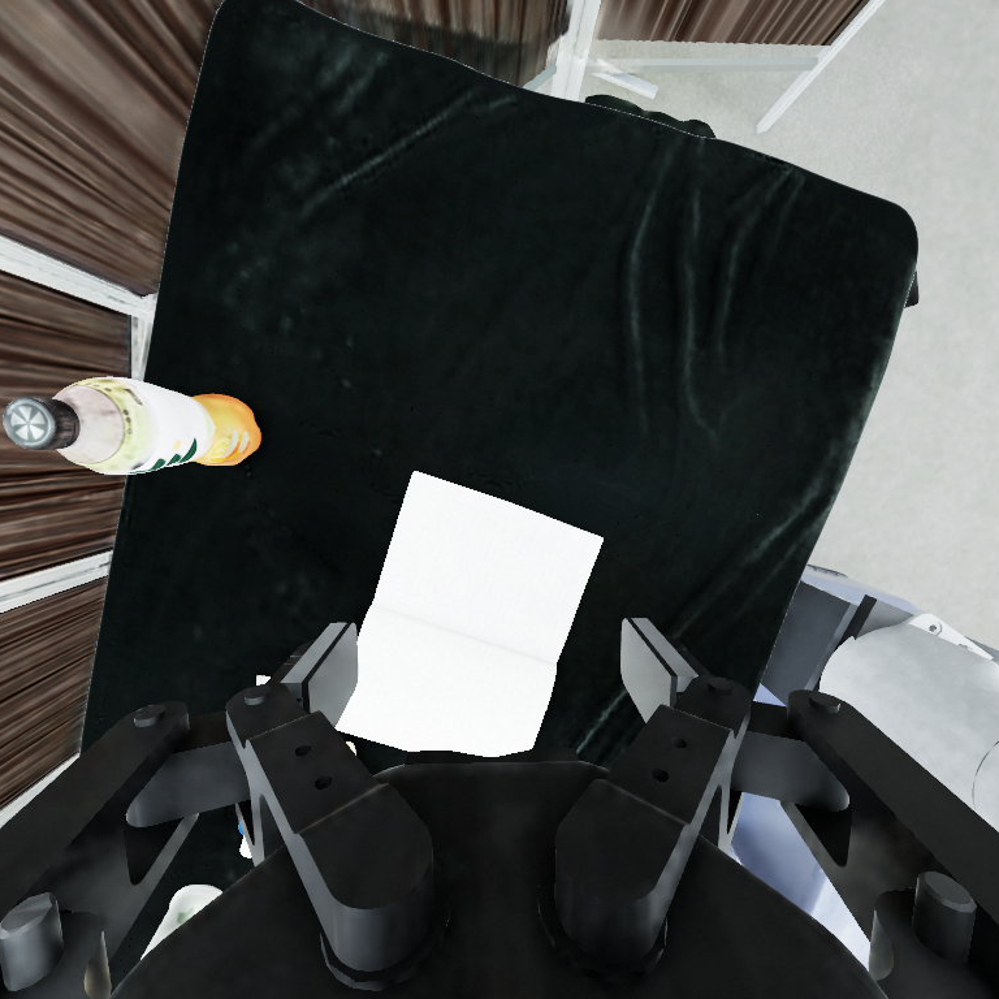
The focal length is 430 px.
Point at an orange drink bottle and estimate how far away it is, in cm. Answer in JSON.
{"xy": [167, 423], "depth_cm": 30.6}
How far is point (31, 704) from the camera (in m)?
0.812
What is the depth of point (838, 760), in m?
0.076
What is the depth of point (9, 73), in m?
0.429
